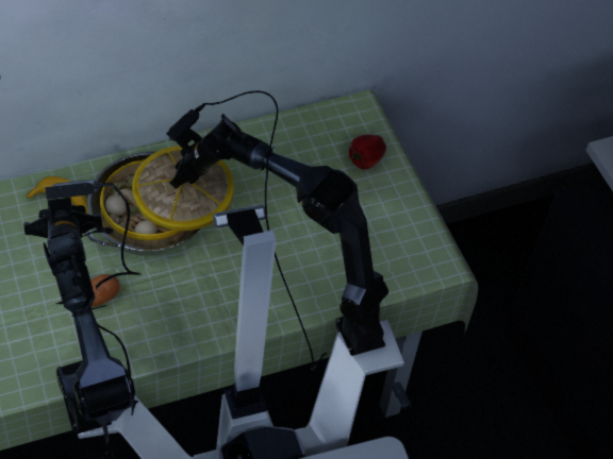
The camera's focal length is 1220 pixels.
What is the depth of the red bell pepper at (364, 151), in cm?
292.2
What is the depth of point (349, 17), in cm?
282.8
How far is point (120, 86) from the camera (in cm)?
275.8
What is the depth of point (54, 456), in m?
3.25
